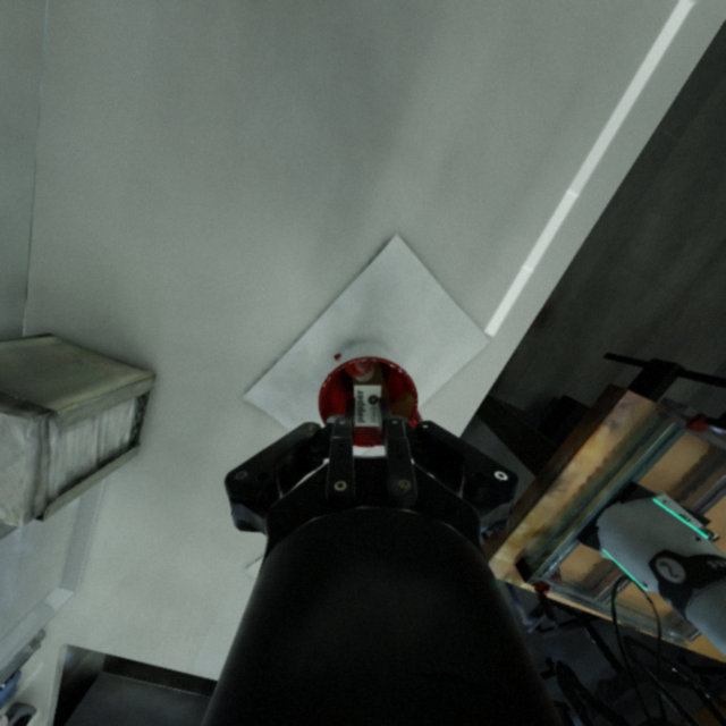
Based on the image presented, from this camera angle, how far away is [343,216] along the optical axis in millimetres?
276

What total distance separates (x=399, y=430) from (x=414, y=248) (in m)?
0.230

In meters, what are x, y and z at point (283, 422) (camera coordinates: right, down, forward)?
(-0.114, 0.085, 0.343)

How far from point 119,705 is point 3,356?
122.4 cm

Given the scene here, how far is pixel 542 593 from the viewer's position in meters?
0.552

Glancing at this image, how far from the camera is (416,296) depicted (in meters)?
0.297

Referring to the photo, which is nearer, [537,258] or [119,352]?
[537,258]

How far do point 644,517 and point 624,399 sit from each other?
0.735 ft

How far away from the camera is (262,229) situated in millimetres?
280

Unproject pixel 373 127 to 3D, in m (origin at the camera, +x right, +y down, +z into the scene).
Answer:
(0.011, -0.249, 0.254)

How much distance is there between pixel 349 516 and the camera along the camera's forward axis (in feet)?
0.207

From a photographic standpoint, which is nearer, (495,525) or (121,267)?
(495,525)

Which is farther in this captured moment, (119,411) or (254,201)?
(119,411)

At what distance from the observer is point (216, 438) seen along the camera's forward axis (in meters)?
0.354

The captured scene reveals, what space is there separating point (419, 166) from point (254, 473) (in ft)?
1.072

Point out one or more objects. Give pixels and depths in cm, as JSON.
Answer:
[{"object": "pepper packet", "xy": [370, 402], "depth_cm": 19.6}, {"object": "napkin holder", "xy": [81, 390], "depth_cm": 25.1}]

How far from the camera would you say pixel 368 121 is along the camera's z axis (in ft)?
0.829

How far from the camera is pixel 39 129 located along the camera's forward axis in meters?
0.253
